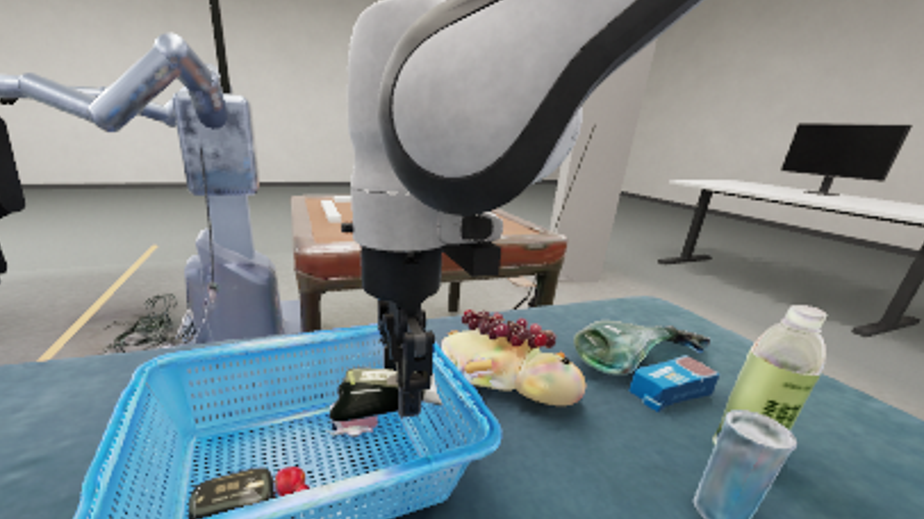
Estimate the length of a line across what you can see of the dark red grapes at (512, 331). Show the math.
Real size ≈ 14.4 cm
Edges: (462, 319), (554, 342)
Size in the image = √((554 − 462)² + (342 − 319)²) = 95 px
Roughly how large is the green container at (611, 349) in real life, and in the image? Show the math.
Real size ≈ 12.8 cm
Edges: (574, 343), (648, 351)
Size in the image = √((648 − 574)² + (351 − 343)²) = 74 px
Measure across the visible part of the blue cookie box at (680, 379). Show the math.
Real size ≈ 12.5 cm
Edges: (635, 394), (711, 370)
Size in the image = √((711 − 635)² + (394 − 370)²) = 80 px
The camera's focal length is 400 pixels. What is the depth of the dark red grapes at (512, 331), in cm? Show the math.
Depth = focal length × real size ÷ size in the image = 400 × 14.4 ÷ 95 = 60.6 cm
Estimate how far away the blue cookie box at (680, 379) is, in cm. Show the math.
Depth = focal length × real size ÷ size in the image = 400 × 12.5 ÷ 80 = 62.5 cm
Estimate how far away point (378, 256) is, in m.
0.33
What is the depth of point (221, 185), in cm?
143.6
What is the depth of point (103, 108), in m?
1.02
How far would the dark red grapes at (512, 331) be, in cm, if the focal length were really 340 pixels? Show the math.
Depth = focal length × real size ÷ size in the image = 340 × 14.4 ÷ 95 = 51.5 cm
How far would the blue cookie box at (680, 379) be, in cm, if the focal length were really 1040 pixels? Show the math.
Depth = focal length × real size ÷ size in the image = 1040 × 12.5 ÷ 80 = 162.5 cm
